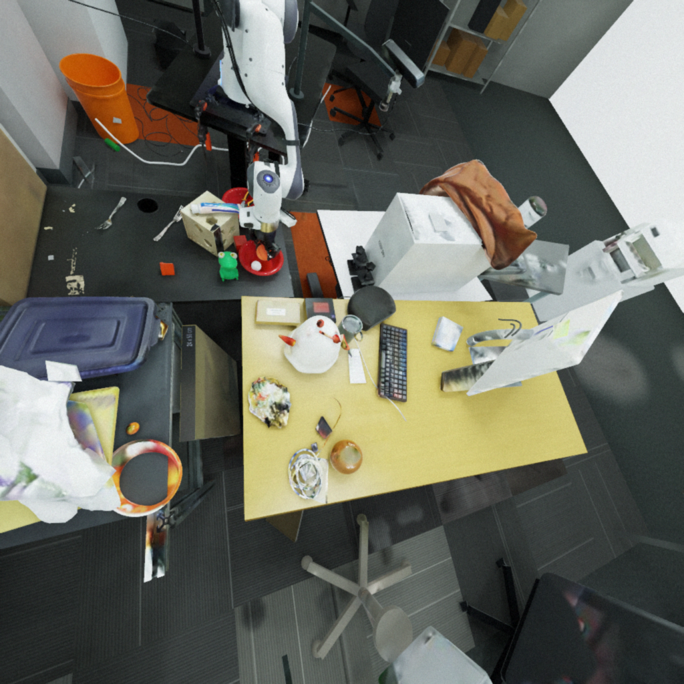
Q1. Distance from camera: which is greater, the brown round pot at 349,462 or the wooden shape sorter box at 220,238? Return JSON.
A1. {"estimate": "wooden shape sorter box"}

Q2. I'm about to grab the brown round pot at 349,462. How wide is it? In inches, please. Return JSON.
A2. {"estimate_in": 4.3}

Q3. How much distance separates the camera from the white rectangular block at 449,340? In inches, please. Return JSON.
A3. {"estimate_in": 49.2}

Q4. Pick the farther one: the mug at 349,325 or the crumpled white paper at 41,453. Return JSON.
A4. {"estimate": "mug"}

